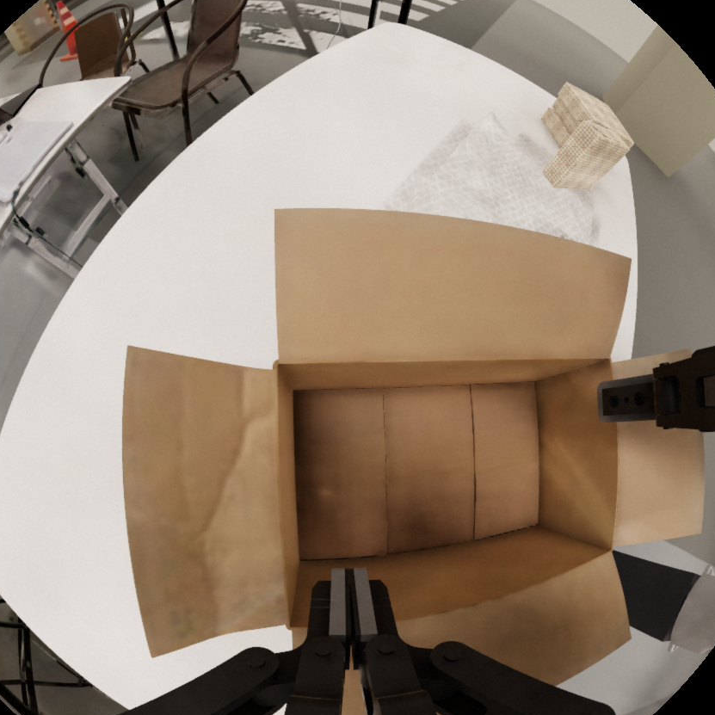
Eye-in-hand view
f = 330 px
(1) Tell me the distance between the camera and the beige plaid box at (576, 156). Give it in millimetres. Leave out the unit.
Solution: 279
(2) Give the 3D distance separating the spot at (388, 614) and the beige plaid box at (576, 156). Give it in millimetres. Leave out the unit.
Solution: 460
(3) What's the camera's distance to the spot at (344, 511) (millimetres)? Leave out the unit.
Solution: 227
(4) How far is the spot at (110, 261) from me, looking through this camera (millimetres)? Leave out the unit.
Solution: 248
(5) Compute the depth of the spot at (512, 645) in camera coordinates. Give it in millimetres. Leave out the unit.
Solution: 115
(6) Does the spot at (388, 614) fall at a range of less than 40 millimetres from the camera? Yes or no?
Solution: No
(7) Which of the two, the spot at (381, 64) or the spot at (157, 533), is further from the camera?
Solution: spot at (381, 64)
